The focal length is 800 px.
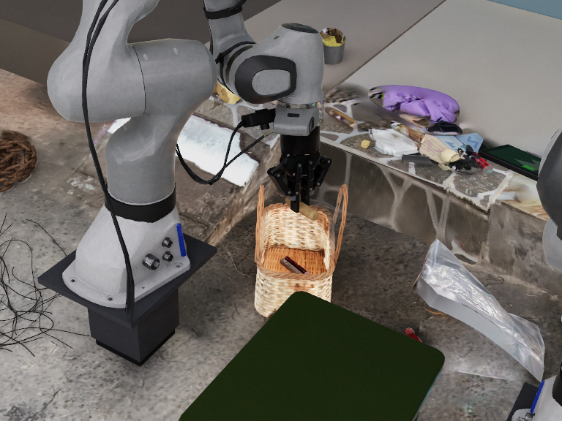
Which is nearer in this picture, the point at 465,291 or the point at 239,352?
the point at 239,352

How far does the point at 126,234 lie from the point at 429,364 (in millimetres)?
523

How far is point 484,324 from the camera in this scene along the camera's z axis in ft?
4.694

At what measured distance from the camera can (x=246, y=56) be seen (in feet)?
4.483

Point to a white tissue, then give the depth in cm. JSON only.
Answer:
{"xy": [384, 139], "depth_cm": 180.5}

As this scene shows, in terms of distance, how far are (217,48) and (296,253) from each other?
492 millimetres

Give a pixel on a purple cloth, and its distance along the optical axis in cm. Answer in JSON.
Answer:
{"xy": [439, 104], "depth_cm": 187.6}

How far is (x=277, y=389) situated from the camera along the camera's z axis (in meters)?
1.177

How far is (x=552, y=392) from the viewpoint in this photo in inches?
41.93

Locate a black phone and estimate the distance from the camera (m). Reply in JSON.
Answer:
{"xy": [513, 154], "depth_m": 1.770}

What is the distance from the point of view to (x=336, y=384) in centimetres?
119.2

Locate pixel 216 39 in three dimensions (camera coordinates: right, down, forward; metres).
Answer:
(-0.115, -0.307, 1.448)

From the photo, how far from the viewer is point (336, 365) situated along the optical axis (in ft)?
4.006

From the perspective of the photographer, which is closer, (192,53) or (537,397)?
(537,397)

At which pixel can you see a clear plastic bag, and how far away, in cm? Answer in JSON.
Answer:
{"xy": [443, 284], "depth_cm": 144.0}

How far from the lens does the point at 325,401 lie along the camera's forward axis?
1.164 m

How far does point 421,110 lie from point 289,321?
0.768 m

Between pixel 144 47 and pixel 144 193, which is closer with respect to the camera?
pixel 144 47

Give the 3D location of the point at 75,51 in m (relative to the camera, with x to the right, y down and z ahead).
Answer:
(-0.294, -0.228, 1.162)

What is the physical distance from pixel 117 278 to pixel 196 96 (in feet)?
1.057

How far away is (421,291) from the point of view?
1.440 meters
